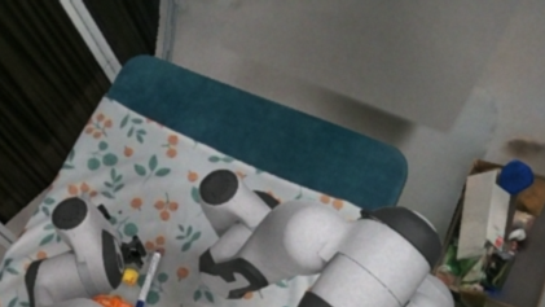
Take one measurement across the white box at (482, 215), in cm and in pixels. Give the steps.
Physical span ≈ 10.0 cm
Edges: (462, 213), (505, 219)
Apparent span = √((505 − 462)² + (219 − 213)²) = 43 px
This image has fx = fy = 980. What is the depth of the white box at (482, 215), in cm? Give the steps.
Depth = focal length × physical span / apparent span = 980 × 10.0 / 43 = 227.9 cm
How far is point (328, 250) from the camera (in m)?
1.302
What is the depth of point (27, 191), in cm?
273.7
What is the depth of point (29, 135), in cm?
255.4
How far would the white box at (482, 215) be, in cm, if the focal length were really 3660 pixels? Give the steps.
Depth = focal length × physical span / apparent span = 3660 × 10.0 / 43 = 851.2 cm
